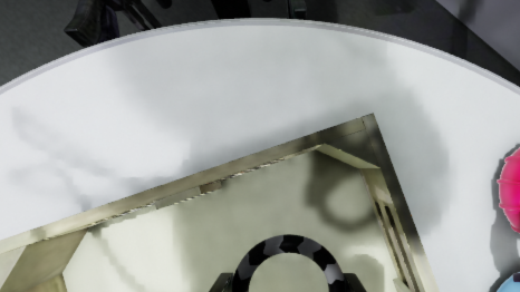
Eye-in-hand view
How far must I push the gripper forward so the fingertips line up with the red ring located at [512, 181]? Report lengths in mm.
53 millimetres
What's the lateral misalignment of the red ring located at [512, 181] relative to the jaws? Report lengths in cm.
Right 17.6 centimetres
